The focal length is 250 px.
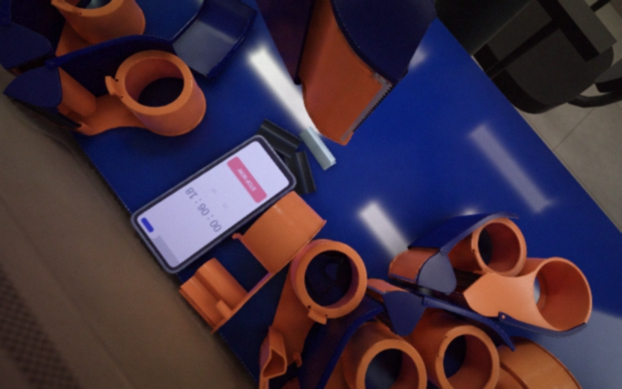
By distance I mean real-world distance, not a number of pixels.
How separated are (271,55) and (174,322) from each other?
33.3cm

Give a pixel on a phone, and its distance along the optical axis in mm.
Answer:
(208, 195), 289 mm

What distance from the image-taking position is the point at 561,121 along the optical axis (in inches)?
54.94

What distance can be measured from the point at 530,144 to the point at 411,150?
202 millimetres

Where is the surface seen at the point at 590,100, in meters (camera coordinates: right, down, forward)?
(0.906, -0.306, 0.823)

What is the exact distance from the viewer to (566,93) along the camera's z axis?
31.32 inches

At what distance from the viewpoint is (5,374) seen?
0.097 meters

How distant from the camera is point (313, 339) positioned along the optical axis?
287mm

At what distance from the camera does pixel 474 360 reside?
29.7 cm

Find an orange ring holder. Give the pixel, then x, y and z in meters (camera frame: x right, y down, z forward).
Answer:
(286, 217), at (-0.023, 0.021, 0.233)

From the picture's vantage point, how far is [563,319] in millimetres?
294

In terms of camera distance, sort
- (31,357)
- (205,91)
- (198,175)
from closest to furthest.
(31,357) < (198,175) < (205,91)

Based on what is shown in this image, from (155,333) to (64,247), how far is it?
8.6cm

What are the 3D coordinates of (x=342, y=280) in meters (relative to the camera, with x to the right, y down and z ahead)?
(0.038, 0.104, 0.305)

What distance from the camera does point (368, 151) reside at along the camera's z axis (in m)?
0.343

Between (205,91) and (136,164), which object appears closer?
(136,164)

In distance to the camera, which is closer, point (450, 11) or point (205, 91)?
point (205, 91)

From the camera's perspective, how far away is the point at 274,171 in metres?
0.307

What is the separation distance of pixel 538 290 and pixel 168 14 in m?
0.619
